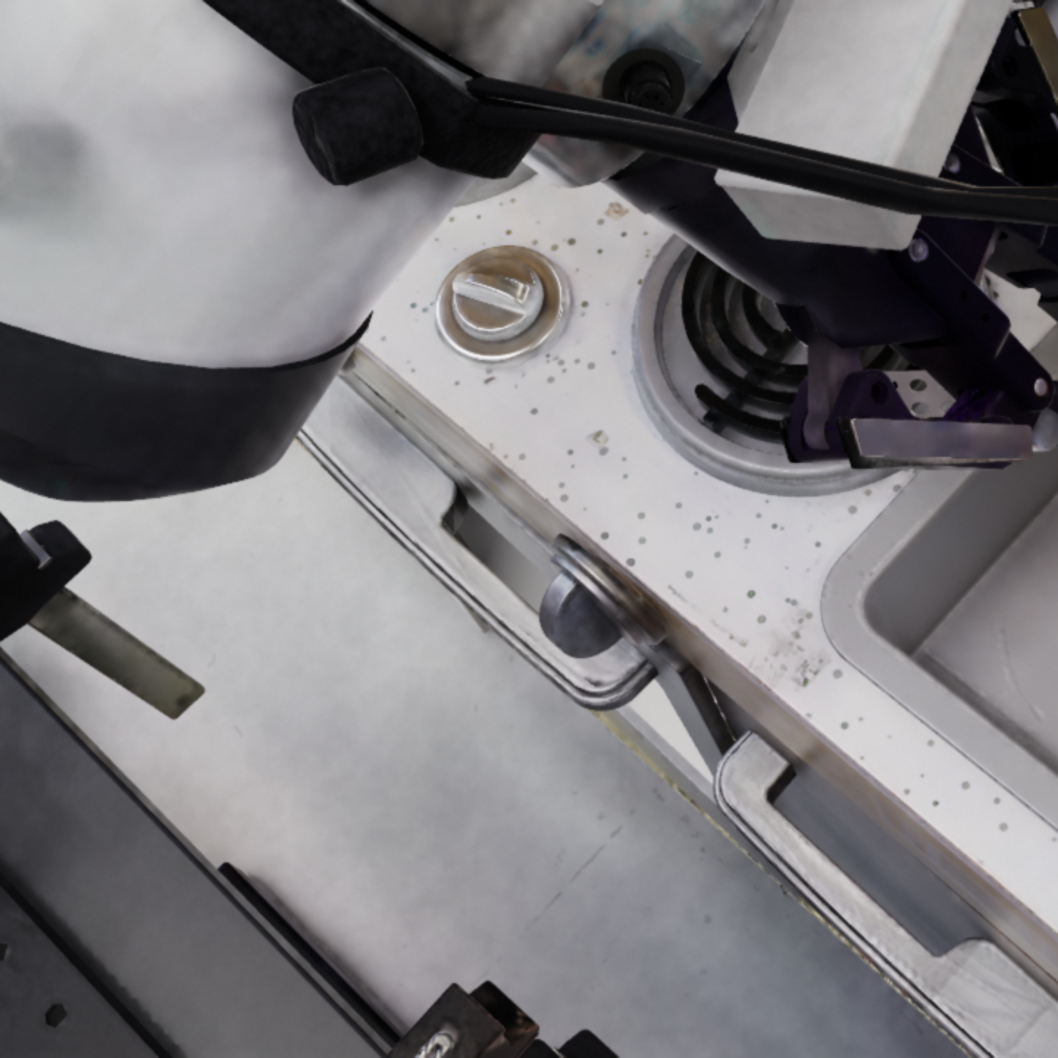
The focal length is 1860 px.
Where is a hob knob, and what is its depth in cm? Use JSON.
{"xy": [497, 315], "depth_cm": 71.3}
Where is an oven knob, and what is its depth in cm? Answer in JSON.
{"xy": [589, 634], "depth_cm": 72.9}
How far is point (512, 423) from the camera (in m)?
0.71
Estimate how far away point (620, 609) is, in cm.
71.0
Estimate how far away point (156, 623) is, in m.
1.34
